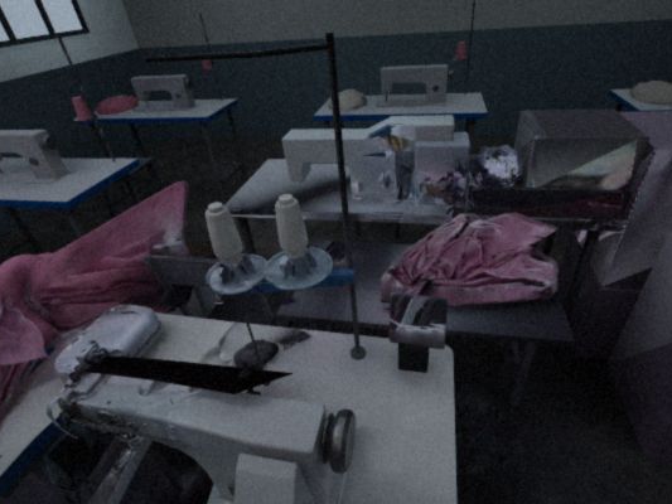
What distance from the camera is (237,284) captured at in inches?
31.53

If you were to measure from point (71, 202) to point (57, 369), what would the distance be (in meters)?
1.284

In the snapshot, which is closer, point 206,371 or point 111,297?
point 206,371

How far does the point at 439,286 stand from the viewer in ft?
4.053

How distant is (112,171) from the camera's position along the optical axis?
2.186 meters

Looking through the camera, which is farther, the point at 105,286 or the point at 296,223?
the point at 105,286

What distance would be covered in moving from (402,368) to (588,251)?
1.049m

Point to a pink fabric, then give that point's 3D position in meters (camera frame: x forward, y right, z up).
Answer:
[483, 253], at (1.242, 0.487, -0.007)

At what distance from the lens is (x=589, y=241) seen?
144.9cm

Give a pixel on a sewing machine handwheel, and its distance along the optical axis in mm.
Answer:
(333, 450), 532 mm

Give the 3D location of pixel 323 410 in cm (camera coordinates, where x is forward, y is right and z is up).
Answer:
(57.5, -1.7, -23.6)

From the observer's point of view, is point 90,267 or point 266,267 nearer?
point 266,267

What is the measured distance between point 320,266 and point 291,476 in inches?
15.63

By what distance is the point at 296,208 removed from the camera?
2.344ft

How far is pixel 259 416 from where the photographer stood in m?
0.577

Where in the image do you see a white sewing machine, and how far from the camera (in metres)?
[249,450], 0.559 metres

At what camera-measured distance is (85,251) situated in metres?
1.176

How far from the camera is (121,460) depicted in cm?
75.5

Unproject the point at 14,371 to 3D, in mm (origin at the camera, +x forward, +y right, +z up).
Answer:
(976, -781, -291)

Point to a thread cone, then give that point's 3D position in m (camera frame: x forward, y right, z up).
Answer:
[222,224], at (0.728, -0.210, 0.050)

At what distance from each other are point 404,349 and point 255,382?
39.4 cm
